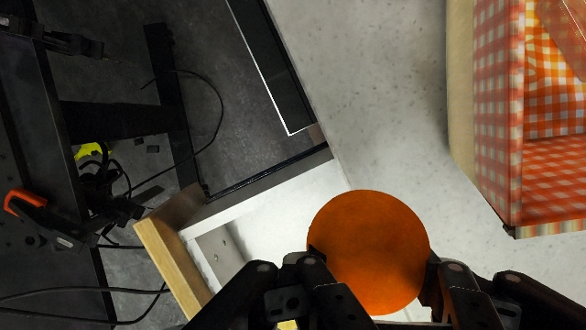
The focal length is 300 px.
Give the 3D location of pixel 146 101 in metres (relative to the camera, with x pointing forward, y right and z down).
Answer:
(1.072, -0.514, -0.224)

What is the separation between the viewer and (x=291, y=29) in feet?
0.706

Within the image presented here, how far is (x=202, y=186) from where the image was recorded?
42.76 inches

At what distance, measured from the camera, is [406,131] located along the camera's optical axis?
22.8 cm

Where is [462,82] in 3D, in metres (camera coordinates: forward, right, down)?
(0.182, 0.102, -0.050)

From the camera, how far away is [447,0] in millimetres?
207

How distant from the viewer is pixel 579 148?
0.198 m

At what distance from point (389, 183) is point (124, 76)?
1104 millimetres

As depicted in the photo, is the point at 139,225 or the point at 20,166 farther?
the point at 20,166

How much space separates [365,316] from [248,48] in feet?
0.828

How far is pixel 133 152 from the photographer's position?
1101 mm

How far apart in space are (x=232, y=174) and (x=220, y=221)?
82.6 centimetres

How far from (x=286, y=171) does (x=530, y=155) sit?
22.4 centimetres

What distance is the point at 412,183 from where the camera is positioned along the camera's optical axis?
235 millimetres

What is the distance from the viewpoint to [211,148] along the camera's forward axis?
1.103m

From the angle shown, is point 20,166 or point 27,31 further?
point 20,166

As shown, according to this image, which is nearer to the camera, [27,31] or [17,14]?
[27,31]

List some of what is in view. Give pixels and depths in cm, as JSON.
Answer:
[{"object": "orange toy", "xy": [393, 235], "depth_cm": 12.5}]
